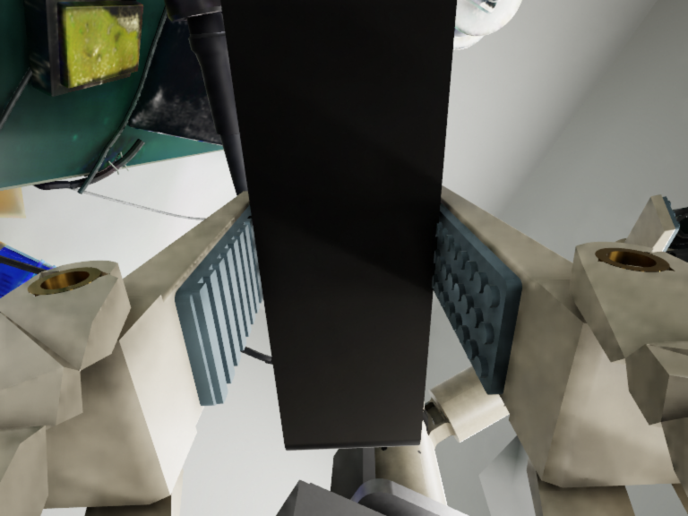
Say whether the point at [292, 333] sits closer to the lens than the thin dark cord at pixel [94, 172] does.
yes
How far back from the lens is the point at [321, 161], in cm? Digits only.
6.9
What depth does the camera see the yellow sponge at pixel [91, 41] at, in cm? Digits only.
21.3
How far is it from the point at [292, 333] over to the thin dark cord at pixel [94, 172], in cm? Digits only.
28.9
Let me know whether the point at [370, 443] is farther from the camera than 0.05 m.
yes
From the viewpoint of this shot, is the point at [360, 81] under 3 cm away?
no
